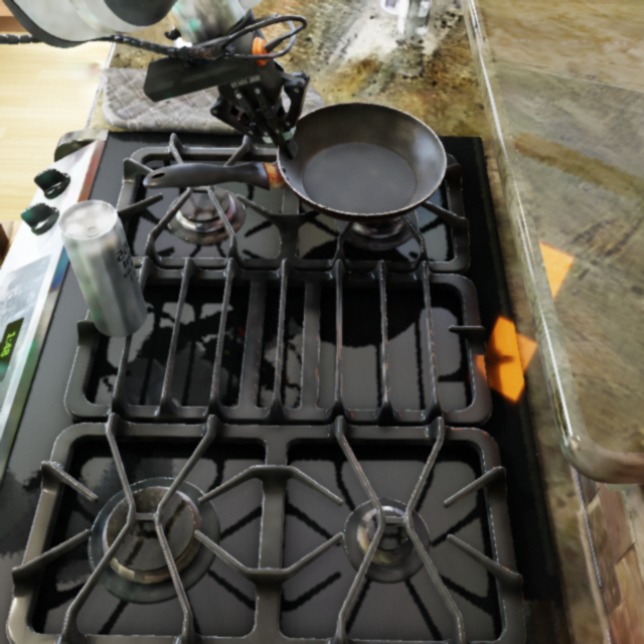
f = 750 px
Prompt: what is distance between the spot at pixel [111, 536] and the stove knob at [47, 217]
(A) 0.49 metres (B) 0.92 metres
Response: A

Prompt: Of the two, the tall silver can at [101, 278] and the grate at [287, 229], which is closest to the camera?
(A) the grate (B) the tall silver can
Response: B

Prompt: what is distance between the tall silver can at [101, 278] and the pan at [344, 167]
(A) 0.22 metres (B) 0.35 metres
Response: B

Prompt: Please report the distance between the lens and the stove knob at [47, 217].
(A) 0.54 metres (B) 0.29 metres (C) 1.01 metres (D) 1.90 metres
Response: C

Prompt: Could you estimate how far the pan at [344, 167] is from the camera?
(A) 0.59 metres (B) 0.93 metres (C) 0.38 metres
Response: B

